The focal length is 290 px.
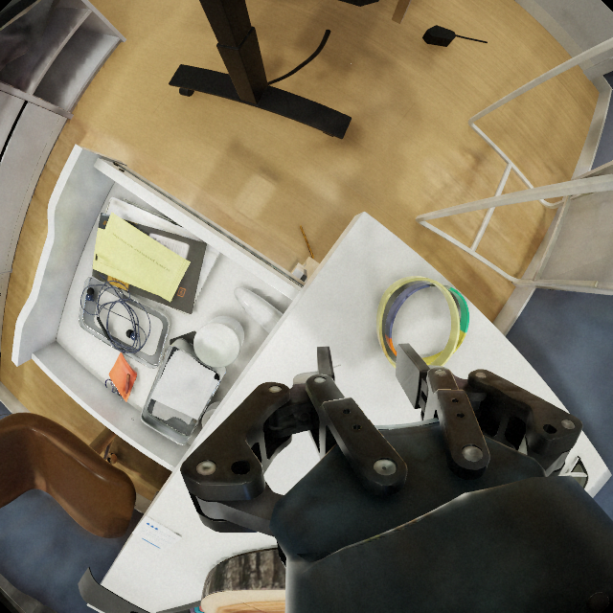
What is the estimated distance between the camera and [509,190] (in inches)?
34.94

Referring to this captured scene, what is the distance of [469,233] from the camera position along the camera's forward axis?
92.6 centimetres

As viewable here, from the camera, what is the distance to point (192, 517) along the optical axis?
0.261m

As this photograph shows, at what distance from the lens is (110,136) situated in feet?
2.687

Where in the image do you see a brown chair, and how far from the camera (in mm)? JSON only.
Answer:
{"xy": [108, 496], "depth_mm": 572}

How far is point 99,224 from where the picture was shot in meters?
0.314

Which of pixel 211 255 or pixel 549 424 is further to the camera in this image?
pixel 211 255

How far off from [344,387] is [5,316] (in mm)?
1787

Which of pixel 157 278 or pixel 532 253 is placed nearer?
pixel 157 278

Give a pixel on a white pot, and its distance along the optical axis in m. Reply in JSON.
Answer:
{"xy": [228, 334], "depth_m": 0.317}

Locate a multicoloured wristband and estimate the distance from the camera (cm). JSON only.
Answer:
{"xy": [407, 294], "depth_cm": 19.5}

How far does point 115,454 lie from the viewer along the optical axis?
1.129 meters

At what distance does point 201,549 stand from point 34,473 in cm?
92.5

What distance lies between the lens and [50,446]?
56.1 centimetres

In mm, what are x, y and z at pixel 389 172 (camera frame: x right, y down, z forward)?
(276, -445, 881)

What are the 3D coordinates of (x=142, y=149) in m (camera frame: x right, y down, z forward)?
(-0.595, -0.567, 0.841)

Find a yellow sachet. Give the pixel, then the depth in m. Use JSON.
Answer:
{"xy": [106, 266], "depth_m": 0.323}

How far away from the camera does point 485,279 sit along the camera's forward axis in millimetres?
964

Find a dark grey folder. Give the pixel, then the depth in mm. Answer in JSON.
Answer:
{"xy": [181, 301], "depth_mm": 342}

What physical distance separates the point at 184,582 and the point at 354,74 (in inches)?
56.32

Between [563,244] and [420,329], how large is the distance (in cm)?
93.5

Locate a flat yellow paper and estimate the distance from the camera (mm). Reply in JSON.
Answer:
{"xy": [127, 240], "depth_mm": 310}

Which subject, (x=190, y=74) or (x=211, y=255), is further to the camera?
(x=190, y=74)
